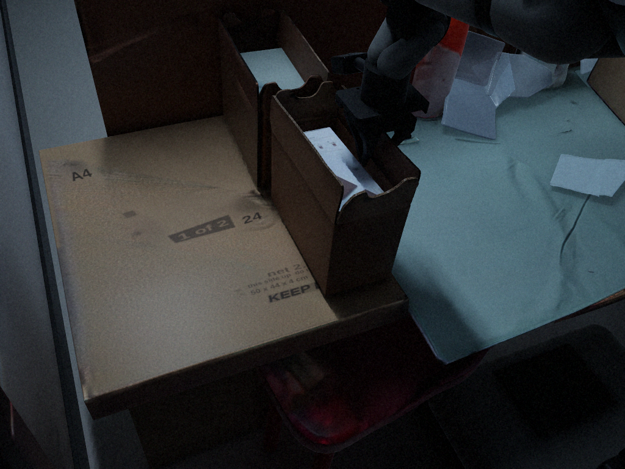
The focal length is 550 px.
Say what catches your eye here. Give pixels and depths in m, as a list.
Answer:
- white folded sheet [587,180]: 1.024 m

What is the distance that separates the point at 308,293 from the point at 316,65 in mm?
339

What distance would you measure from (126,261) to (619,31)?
25.40 inches

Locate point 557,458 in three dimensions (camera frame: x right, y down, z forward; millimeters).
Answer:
(453, 414, 1019)

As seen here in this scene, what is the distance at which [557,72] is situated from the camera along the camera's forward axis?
49.72 inches

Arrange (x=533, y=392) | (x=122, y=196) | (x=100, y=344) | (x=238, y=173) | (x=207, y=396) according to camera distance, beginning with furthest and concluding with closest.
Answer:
1. (x=533, y=392)
2. (x=207, y=396)
3. (x=238, y=173)
4. (x=122, y=196)
5. (x=100, y=344)

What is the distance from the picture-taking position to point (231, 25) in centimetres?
90.4

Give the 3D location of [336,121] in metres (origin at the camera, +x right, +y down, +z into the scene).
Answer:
(0.036, -0.168, 0.825)

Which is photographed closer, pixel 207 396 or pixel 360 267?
pixel 360 267

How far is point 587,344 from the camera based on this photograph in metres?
1.20

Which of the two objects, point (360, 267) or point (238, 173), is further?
point (238, 173)

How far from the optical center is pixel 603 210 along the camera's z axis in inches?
38.90

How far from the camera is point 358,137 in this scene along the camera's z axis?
0.73 meters

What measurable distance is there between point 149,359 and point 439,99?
2.523ft

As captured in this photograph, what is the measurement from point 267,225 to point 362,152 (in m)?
0.20

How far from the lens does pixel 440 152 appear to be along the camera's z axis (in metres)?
1.08

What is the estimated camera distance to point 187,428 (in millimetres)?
1089

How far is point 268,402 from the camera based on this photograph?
1.16m
